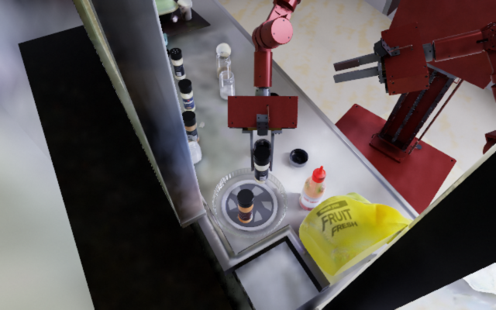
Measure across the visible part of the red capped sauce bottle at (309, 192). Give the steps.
Physical span ≈ 5.6 cm
Opposite edges: (301, 190), (322, 197)
Span in the image = √((322 − 301)² + (197 − 190)²) = 22 px
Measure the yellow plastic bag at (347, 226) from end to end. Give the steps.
Physical span ≈ 19.6 cm
Opposite edges: (308, 251), (384, 204)
Span in the image = √((384 − 308)² + (251 − 204)²) = 89 px
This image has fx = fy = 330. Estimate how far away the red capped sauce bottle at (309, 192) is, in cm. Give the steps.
Distance = focal length × physical span ÷ span in the image = 330 × 5.6 ÷ 22 = 84.0 cm
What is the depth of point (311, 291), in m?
0.773
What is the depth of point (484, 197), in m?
0.468
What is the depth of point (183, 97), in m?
1.031
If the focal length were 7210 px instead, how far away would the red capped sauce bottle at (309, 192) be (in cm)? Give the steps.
Distance = focal length × physical span ÷ span in the image = 7210 × 5.6 ÷ 22 = 1835.3 cm
